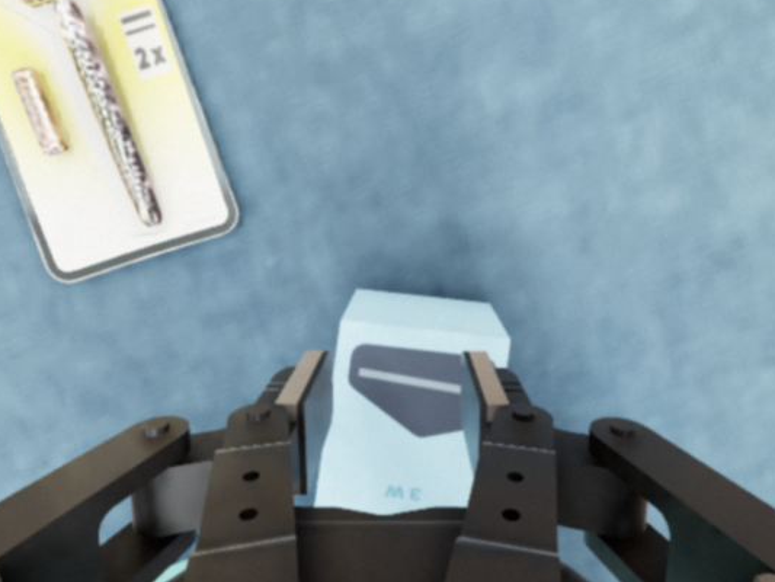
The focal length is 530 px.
**How far across, left or right, is the razor blister pack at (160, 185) from the jaws? Say it as you would aloud.**
Twelve centimetres left.

**Are my finger tips less than 11 centimetres off from the point at (25, 136)? Return a boolean.**
False

**Is the point at (183, 560) at a distance of less than 48 centimetres from the tips of the gripper fingers? Return a boolean.**
True

**How much lateral travel brings the tool tip in line with the point at (44, 134)? Say it as you would aloud.**
Seventeen centimetres left.

